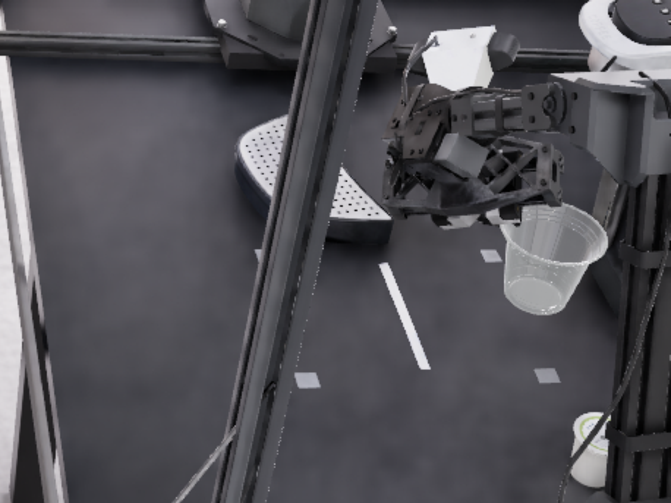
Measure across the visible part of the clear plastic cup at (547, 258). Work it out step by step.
Real size ≈ 8.4 cm
Edge pixels: (505, 262), (602, 255)
Size in the image = √((602 - 505)² + (262 - 255)²) = 97 px
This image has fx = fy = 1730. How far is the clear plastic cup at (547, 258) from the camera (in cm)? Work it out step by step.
Distance = focal length × real size / size in the image = 1730 × 8.4 / 97 = 149.8 cm
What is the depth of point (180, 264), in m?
1.540
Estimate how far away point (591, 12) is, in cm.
140.4
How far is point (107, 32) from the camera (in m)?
1.837
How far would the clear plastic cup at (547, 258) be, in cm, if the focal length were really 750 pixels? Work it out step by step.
Distance = focal length × real size / size in the image = 750 × 8.4 / 97 = 64.9 cm
